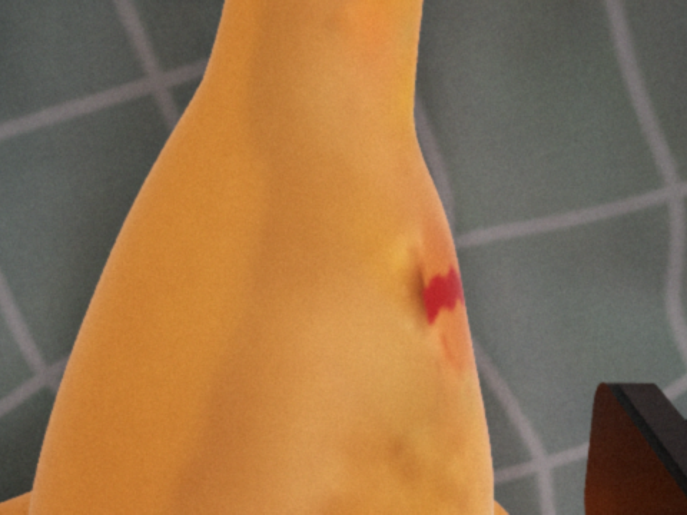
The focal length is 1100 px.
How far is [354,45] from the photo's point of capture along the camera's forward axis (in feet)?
0.487

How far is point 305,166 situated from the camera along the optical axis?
14.9 centimetres

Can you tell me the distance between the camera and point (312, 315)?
5.76 inches

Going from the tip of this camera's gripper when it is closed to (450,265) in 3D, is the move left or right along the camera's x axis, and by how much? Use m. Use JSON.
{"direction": "right", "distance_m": 0.025}

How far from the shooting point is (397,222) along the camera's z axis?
153 mm

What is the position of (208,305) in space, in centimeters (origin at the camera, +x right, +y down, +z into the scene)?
(-1.8, 0.6, 14.7)

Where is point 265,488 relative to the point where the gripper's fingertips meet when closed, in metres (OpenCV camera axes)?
(-0.001, 0.007, -0.009)

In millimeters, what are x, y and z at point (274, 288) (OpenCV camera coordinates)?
(-9, 4, 146)

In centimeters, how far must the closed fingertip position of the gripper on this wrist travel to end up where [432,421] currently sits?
2.2

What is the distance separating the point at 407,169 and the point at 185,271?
3.5 cm

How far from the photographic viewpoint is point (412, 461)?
0.501 ft

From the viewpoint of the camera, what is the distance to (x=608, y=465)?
0.141 metres

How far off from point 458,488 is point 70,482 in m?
0.056

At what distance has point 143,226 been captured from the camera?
157mm

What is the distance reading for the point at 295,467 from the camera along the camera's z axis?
0.145 meters

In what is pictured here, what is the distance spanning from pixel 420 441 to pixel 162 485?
0.118 ft

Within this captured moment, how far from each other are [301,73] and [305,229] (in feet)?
0.069

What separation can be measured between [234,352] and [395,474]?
0.028 meters

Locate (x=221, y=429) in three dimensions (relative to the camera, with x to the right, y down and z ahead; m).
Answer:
(-0.016, 0.023, 0.145)

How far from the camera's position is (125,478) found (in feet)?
0.492
